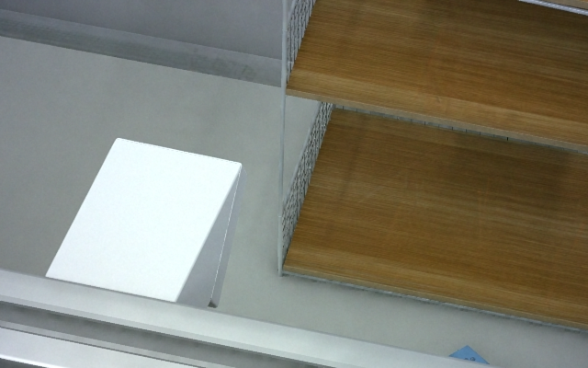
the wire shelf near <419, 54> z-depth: 2.0m
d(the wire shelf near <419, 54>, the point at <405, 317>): 0.3m
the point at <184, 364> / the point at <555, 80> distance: 1.1m
